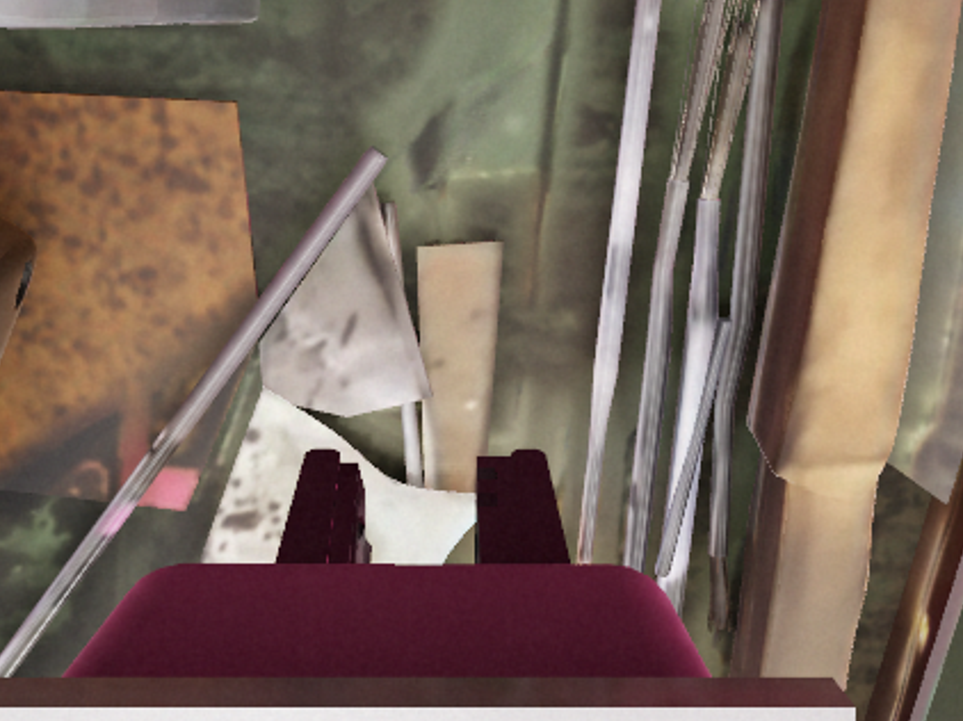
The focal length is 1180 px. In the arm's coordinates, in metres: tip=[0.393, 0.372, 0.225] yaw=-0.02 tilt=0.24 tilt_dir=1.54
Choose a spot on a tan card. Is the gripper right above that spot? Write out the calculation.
Tan card: pixel (459, 441)
Going straight down, the gripper lands at: (433, 248)
Error right in the image ≈ 0.006 m
Error up in the image ≈ -0.044 m
Image right, in the arm's axes = (cos(yaw), sin(yaw)) = (cos(-0.02), sin(-0.02)) = (1.000, -0.020)
Image up, in the arm's axes = (-sin(yaw), cos(yaw)) = (0.020, 1.000)
Move = error right · image right + error up · image up = 0.006 · (1.000, -0.020) + (-0.044) · (0.020, 1.000) = (0.005, -0.044) m
Goal = tip + move = (0.393, 0.372) + (0.005, -0.044) = (0.398, 0.328) m
Distance to move = √(0.005² + (-0.044)²) = 0.044 m
Lined up (within 0.02 m)? 0.044 ≥ 0.02, so no
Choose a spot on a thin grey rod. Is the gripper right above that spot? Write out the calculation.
Thin grey rod: pixel (621, 211)
Going straight down, the gripper lands at: (433, 248)
Error right in the image ≈ 0.039 m
Error up in the image ≈ 0.009 m
Image right, in the arm's axes = (cos(yaw), sin(yaw)) = (cos(-0.02), sin(-0.02)) = (1.000, -0.020)
Image up, in the arm's axes = (-sin(yaw), cos(yaw)) = (0.020, 1.000)
Move = error right · image right + error up · image up = 0.039 · (1.000, -0.020) + 0.009 · (0.020, 1.000) = (0.039, 0.008) m
Goal = tip + move = (0.393, 0.372) + (0.039, 0.008) = (0.432, 0.380) m
Distance to move = √(0.039² + 0.008²) = 0.040 m
Lined up (within 0.02 m)? 0.040 ≥ 0.02, so no
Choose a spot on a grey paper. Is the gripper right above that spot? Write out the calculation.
Grey paper: pixel (359, 325)
Going straight down, the gripper lands at: (433, 248)
Error right in the image ≈ -0.016 m
Error up in the image ≈ -0.016 m
Image right, in the arm's axes = (cos(yaw), sin(yaw)) = (cos(-0.02), sin(-0.02)) = (1.000, -0.020)
Image up, in the arm's axes = (-sin(yaw), cos(yaw)) = (0.020, 1.000)
Move = error right · image right + error up · image up = -0.016 · (1.000, -0.020) + (-0.016) · (0.020, 1.000) = (-0.016, -0.016) m
Goal = tip + move = (0.393, 0.372) + (-0.016, -0.016) = (0.377, 0.356) m
Distance to move = √((-0.016)² + (-0.016)²) = 0.023 m
Lined up (within 0.02 m)? 0.023 ≥ 0.02, so no
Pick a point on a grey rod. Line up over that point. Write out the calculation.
Grey rod: pixel (5, 667)
Going straight down, the gripper lands at: (433, 248)
Error right in the image ≈ -0.099 m
Error up in the image ≈ -0.098 m
Image right, in the arm's axes = (cos(yaw), sin(yaw)) = (cos(-0.02), sin(-0.02)) = (1.000, -0.020)
Image up, in the arm's axes = (-sin(yaw), cos(yaw)) = (0.020, 1.000)
Move = error right · image right + error up · image up = -0.099 · (1.000, -0.020) + (-0.098) · (0.020, 1.000) = (-0.101, -0.096) m
Goal = tip + move = (0.393, 0.372) + (-0.101, -0.096) = (0.292, 0.276) m
Distance to move = √((-0.101)² + (-0.096)²) = 0.139 m
Already lined up (within 0.02 m)? 0.139 ≥ 0.02, so no
